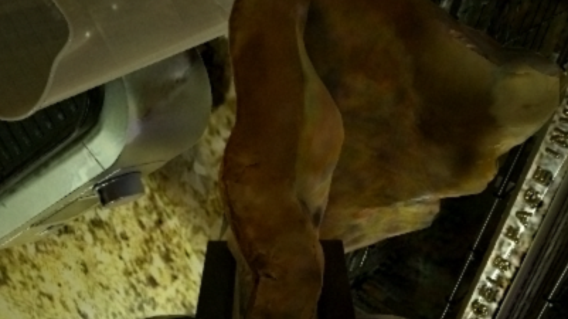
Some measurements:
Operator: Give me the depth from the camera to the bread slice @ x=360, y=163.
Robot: approx. 197 mm
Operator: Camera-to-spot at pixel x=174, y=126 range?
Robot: approx. 499 mm
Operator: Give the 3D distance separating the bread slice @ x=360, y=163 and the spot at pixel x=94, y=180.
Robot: approx. 348 mm
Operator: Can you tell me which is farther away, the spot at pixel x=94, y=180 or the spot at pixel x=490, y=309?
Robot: the spot at pixel x=94, y=180
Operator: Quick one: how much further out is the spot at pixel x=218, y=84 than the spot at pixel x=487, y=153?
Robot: approx. 343 mm
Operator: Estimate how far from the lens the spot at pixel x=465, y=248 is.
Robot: approx. 346 mm
